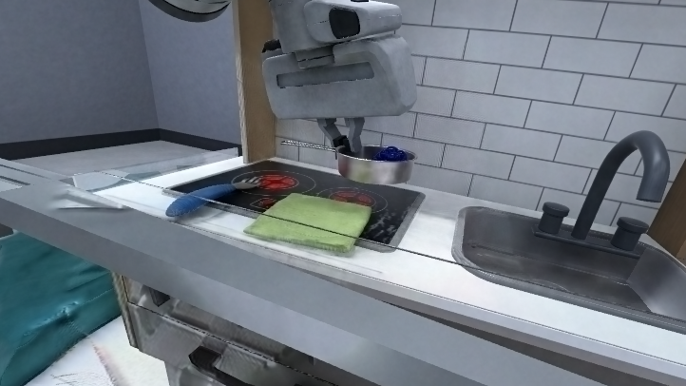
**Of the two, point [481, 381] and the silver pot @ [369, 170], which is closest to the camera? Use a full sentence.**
Between point [481, 381] and the silver pot @ [369, 170], the lens is nearest to point [481, 381].

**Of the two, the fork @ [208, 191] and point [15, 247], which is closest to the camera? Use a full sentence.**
Between the fork @ [208, 191] and point [15, 247], the lens is nearest to the fork @ [208, 191].

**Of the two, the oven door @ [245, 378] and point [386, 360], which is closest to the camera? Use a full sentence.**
Between the oven door @ [245, 378] and point [386, 360], the lens is nearest to point [386, 360].

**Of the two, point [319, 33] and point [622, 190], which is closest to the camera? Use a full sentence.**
Between point [319, 33] and point [622, 190], the lens is nearest to point [319, 33].

